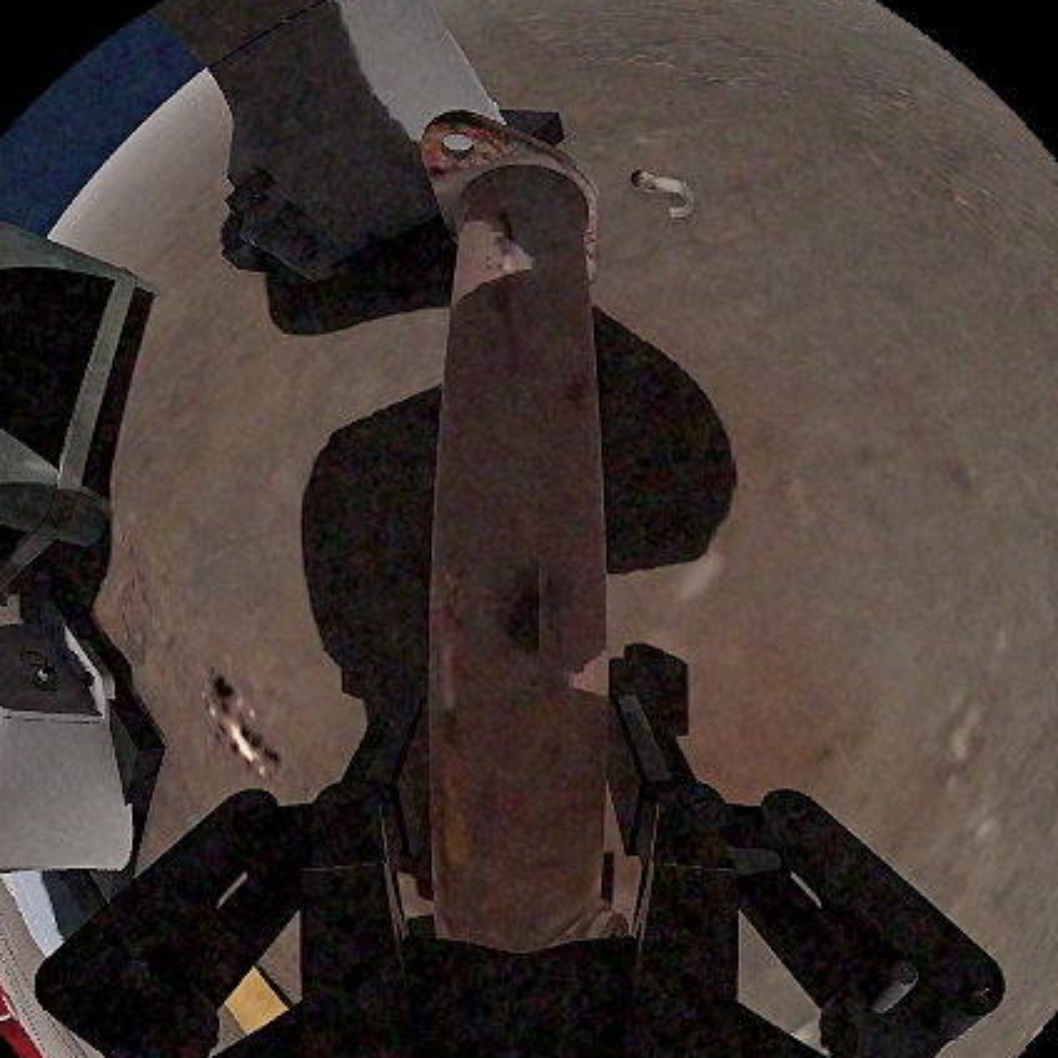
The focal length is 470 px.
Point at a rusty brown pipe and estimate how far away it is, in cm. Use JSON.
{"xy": [547, 502], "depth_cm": 9.8}
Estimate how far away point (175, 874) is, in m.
0.051
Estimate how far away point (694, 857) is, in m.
0.062
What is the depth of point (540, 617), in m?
0.094
